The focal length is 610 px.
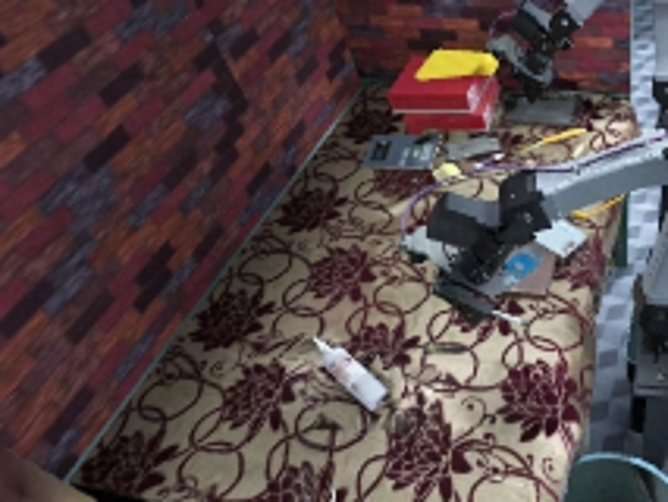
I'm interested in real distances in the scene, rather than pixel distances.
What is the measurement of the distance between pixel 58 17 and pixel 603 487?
1.330 meters

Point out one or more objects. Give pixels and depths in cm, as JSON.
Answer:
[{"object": "red box", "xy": [421, 101], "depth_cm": 160.7}]

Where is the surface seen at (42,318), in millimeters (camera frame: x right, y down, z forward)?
(-413, 118, 1208)

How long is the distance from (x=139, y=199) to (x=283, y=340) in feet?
1.184

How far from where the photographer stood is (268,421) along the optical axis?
118.9 cm

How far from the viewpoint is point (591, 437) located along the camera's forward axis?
1.557 metres

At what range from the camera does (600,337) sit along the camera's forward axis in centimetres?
176.5

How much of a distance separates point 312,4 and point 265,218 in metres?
0.550

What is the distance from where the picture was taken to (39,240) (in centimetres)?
119.3

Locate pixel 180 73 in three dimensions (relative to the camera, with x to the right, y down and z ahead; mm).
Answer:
(-242, -330, 1384)

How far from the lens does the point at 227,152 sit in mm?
1503

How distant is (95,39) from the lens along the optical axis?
4.069 feet

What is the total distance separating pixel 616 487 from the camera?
1.236 m

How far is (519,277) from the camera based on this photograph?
118.6 cm
